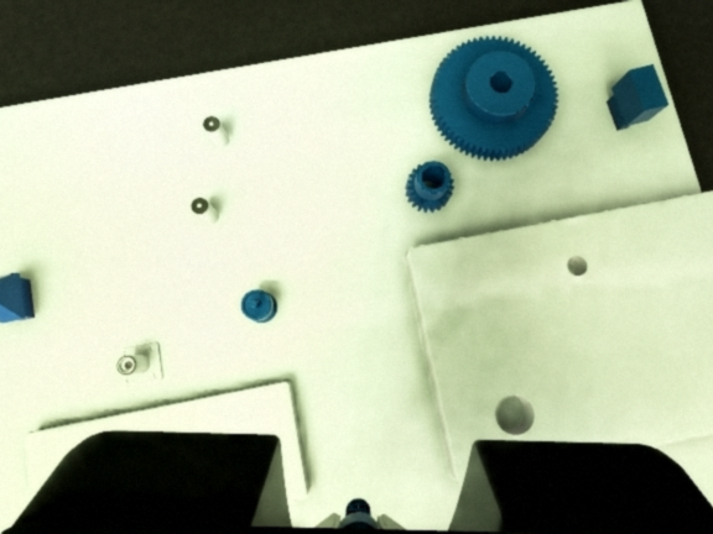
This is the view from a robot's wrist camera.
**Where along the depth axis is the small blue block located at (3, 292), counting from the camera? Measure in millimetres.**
218mm.

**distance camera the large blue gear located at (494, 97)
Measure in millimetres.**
234mm.

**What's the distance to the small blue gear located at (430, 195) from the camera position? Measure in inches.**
9.1in.

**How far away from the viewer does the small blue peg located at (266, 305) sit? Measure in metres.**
0.225m.

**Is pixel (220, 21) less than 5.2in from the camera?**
Nope.

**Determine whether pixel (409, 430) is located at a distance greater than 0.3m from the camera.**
Nope.

